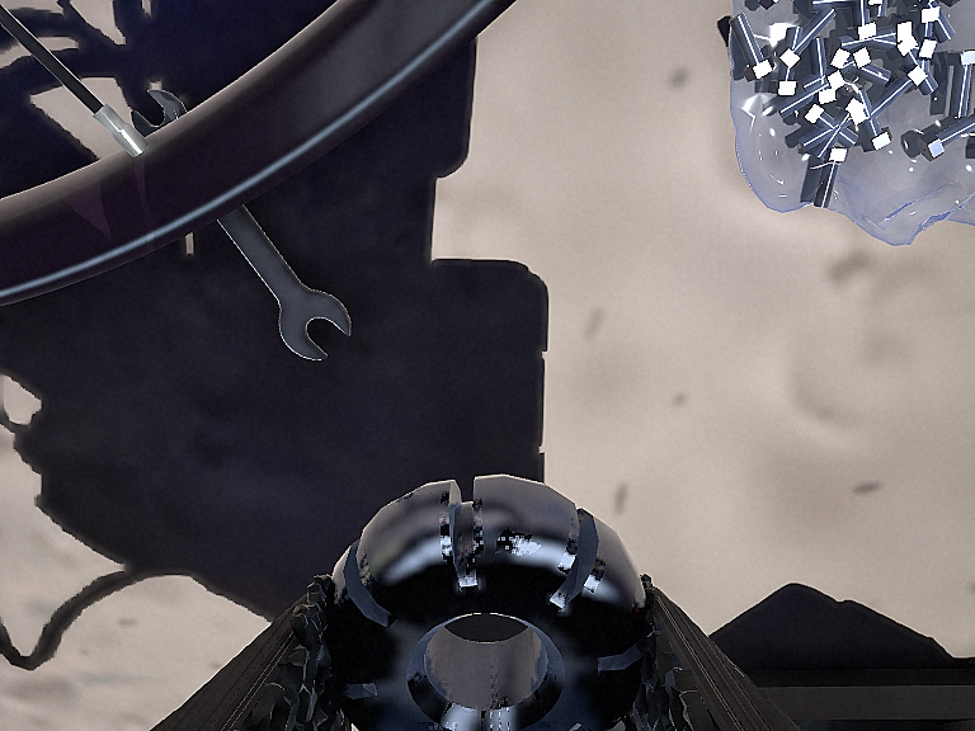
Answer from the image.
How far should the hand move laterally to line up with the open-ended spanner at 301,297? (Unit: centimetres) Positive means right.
-4.3
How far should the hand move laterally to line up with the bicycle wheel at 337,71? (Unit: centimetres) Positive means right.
-2.3
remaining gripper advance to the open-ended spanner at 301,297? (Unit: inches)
3.0
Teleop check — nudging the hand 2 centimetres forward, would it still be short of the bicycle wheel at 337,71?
yes
